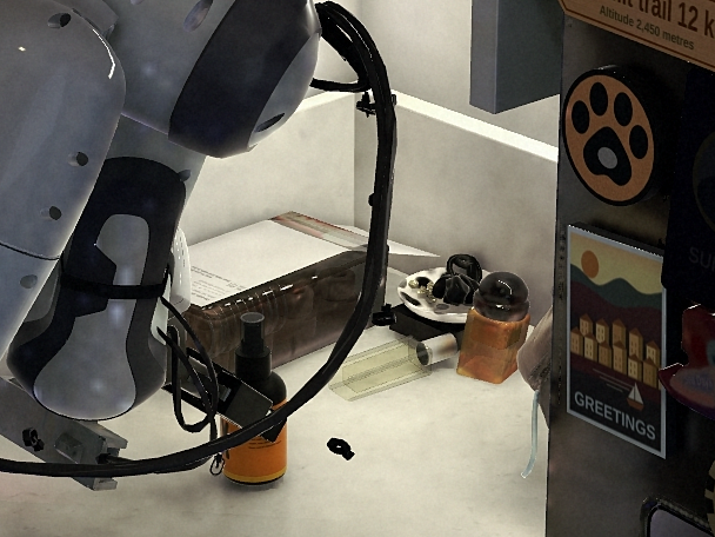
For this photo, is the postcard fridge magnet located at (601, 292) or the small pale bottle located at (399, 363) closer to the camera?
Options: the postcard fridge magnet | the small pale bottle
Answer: the postcard fridge magnet
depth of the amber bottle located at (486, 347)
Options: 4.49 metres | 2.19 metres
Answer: 2.19 metres
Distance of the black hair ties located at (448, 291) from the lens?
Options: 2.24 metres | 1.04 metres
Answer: 2.24 metres
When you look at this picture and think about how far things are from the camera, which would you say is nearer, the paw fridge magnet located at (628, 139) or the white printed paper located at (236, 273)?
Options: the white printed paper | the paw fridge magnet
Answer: the paw fridge magnet
